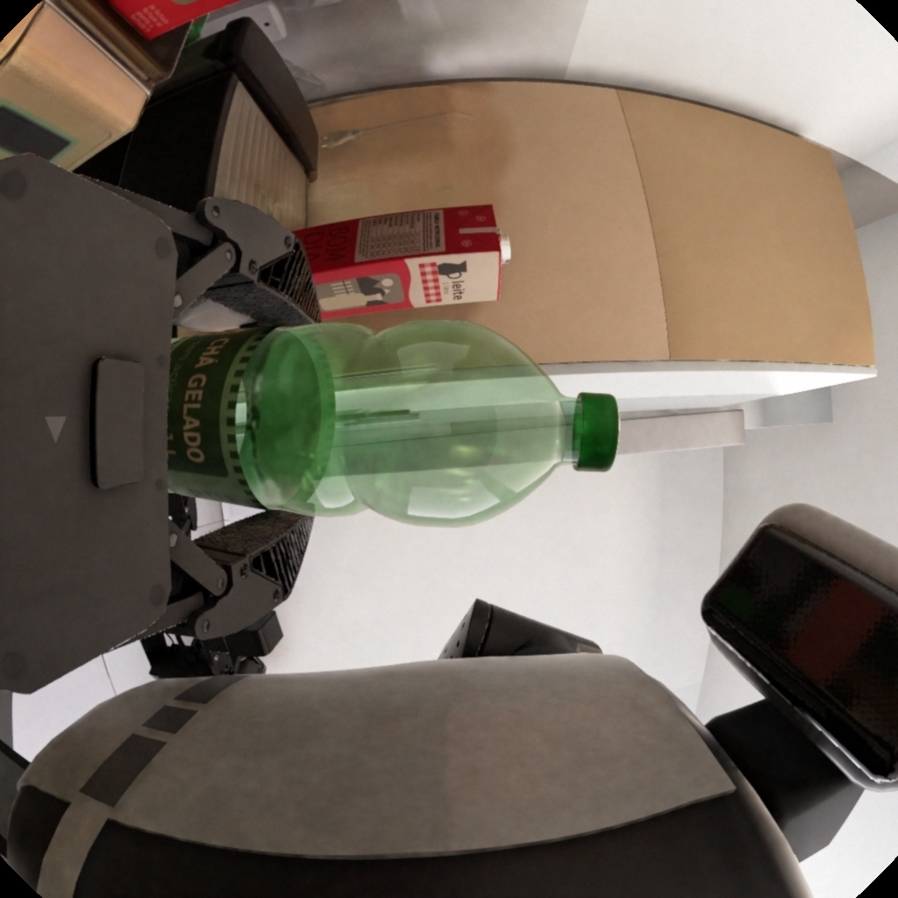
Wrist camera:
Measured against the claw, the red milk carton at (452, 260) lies right.
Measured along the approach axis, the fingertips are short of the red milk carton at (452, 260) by 15.1 centimeters.
